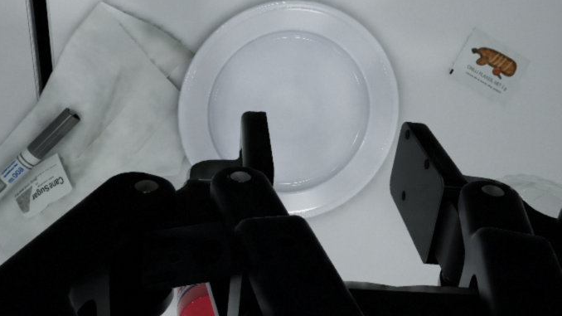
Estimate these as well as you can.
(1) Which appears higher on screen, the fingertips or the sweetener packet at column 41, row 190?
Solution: The fingertips
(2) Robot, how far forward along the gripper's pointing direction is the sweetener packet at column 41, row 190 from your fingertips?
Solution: 290 mm
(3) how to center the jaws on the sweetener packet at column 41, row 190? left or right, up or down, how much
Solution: Left 191 mm and down 176 mm
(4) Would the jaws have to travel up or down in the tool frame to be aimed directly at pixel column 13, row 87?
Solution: Down
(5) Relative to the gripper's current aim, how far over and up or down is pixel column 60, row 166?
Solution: Left 175 mm and down 157 mm
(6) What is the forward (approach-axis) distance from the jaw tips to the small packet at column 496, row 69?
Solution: 359 mm
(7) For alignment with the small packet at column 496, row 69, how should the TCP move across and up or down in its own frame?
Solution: Right 203 mm and down 94 mm
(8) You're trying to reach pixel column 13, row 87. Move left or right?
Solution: Left
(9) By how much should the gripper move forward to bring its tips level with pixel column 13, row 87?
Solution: 315 mm
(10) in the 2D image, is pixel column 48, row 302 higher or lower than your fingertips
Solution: Lower
